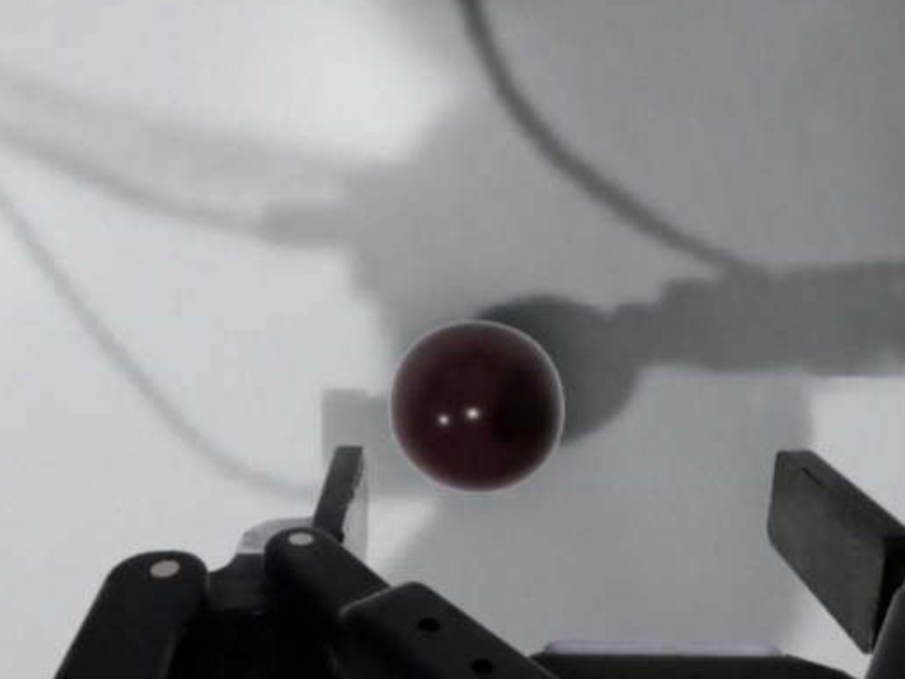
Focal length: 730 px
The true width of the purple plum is 51 millimetres.
